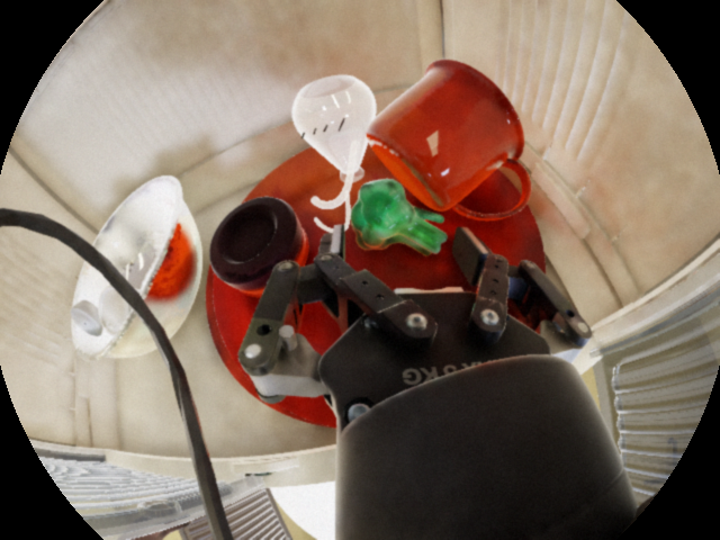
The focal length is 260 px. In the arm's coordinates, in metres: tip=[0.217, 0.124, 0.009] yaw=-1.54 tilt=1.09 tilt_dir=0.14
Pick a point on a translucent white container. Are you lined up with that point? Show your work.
Translucent white container: pixel (327, 109)
Where the gripper would land if it went straight down: (399, 245)
Error right in the picture: about -0.031 m
Error up in the picture: about 0.056 m
Picture right, in the arm's axes = (cos(yaw), sin(yaw)) = (cos(-1.54), sin(-1.54)) = (0.031, -1.000)
Picture up, in the arm's axes = (-sin(yaw), cos(yaw)) = (1.000, 0.031)
Move = error right * picture right + error up * picture up = -0.031 * (0.031, -1.000) + 0.056 * (1.000, 0.031) = (0.055, 0.033) m
Goal = tip + move = (0.217, 0.124) + (0.055, 0.033) = (0.272, 0.157) m
Distance to move = sqrt(0.055^2 + 0.033^2) = 0.064 m
Lined up (within 0.02 m)? 0.064 >= 0.02, so no
